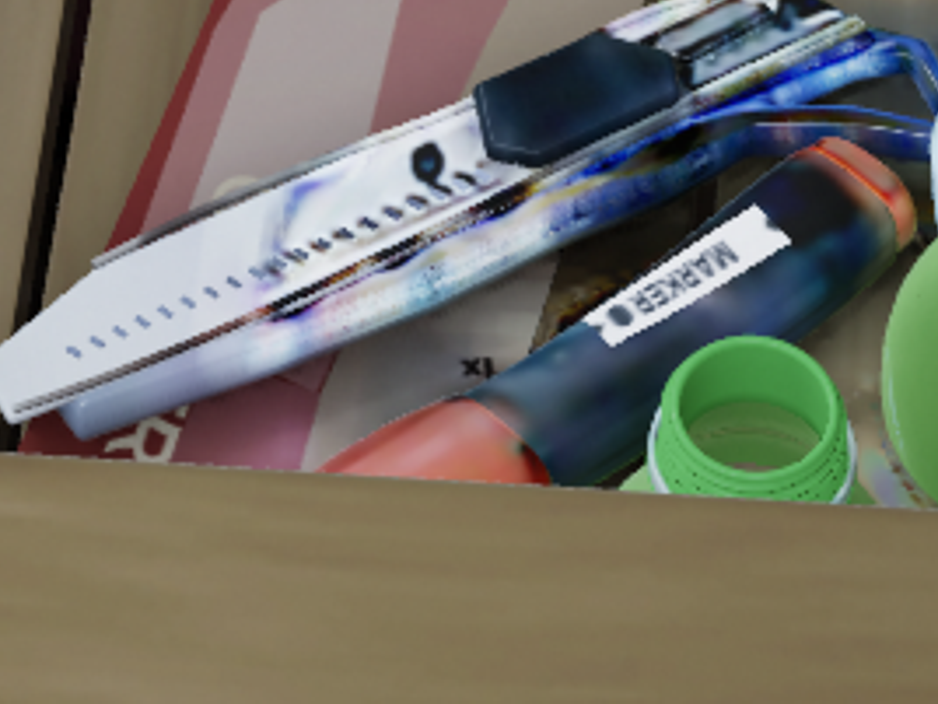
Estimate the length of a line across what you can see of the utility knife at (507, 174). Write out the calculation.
Real span ~ 14.8 cm
Endpoints: (7, 340), (923, 38)
Span in pixels = sqrt((923 - 7)**2 + (340 - 38)**2) = 964 px
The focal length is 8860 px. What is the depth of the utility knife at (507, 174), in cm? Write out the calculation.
Distance from the camera = focal length * real span / span in pixels = 8860 * 14.8 / 964 = 136.0 cm
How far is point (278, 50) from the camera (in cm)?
137.0
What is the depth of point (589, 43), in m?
1.347
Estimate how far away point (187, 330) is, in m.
1.327
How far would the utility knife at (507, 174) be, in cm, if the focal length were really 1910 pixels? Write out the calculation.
Distance from the camera = focal length * real span / span in pixels = 1910 * 14.8 / 964 = 29.3 cm
